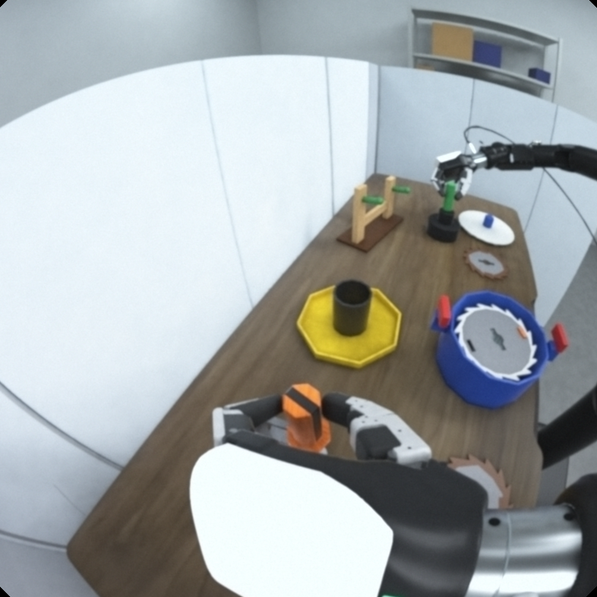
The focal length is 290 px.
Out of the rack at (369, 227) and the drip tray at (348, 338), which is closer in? The drip tray is closer.
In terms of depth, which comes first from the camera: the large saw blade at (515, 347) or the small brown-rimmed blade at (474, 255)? The large saw blade is closer to the camera.
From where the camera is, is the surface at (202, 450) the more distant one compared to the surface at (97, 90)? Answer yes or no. yes
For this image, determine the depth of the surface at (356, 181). Roughly 91.9 cm.
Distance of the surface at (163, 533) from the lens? It's roughly 26.8 cm from the lens.
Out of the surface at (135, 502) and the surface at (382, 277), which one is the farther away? That would be the surface at (382, 277).
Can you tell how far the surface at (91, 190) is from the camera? 22.0 cm from the camera.
